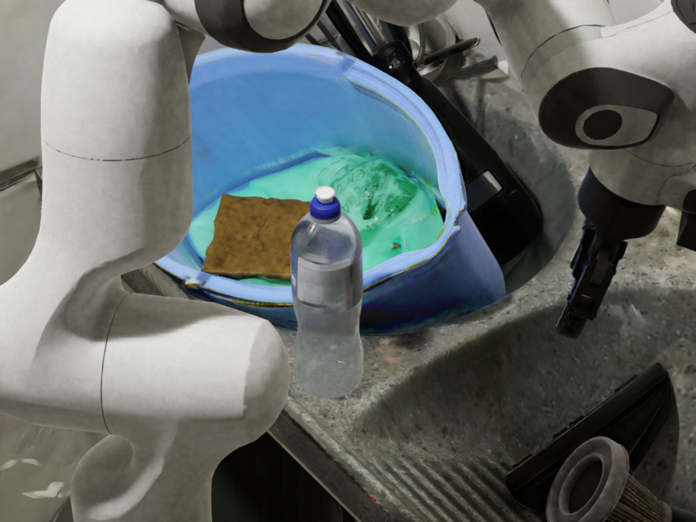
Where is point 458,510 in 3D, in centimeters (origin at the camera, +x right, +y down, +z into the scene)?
(10.3, 23.1, 237.2)

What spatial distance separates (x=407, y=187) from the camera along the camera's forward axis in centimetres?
263.4

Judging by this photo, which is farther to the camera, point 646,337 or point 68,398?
point 646,337

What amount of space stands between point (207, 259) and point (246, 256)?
4.0 centimetres

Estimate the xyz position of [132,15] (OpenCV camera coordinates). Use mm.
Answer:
(-152, -173, 1805)

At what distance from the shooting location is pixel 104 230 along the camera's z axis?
6.063ft

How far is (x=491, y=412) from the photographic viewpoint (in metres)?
2.543

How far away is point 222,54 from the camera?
270.6 centimetres

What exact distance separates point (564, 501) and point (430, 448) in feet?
0.474

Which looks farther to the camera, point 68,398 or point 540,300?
point 540,300

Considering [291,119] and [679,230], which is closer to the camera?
[679,230]

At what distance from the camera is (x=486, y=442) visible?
2.533m

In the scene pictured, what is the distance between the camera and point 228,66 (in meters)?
2.712

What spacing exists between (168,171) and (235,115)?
0.909 meters

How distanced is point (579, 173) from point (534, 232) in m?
0.079

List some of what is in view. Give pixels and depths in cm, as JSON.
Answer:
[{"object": "clear plastic bottle", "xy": [318, 339], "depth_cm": 238.9}]

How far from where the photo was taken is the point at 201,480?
6.482 feet

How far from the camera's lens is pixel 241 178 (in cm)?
279.2
